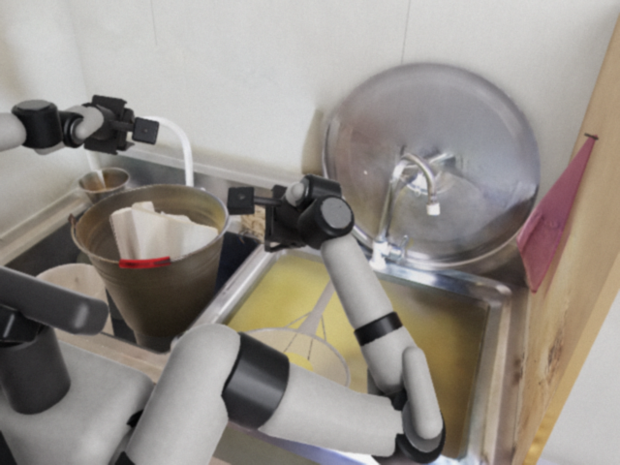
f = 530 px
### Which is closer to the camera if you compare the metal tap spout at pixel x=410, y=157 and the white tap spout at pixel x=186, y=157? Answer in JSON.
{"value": "metal tap spout"}

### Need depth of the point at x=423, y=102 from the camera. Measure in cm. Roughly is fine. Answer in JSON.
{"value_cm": 106}

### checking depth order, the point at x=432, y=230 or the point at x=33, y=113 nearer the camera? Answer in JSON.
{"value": "point at x=33, y=113"}

